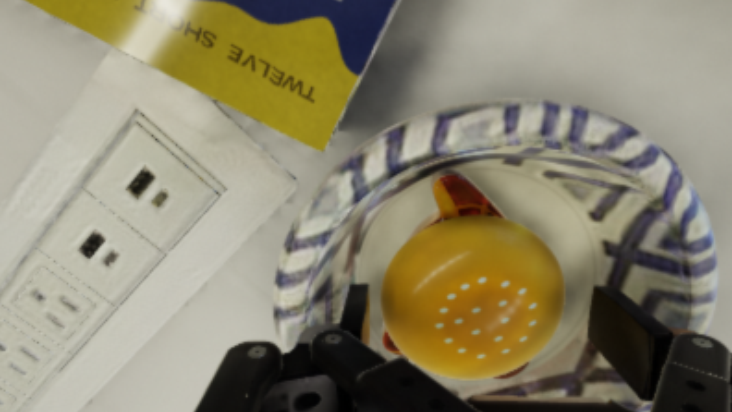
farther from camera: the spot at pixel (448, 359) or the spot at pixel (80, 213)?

the spot at pixel (80, 213)

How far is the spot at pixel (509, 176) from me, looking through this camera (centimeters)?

16.1 centimetres

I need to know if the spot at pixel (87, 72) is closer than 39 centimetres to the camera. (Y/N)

Y

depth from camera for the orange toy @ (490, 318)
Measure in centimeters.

14.6 centimetres

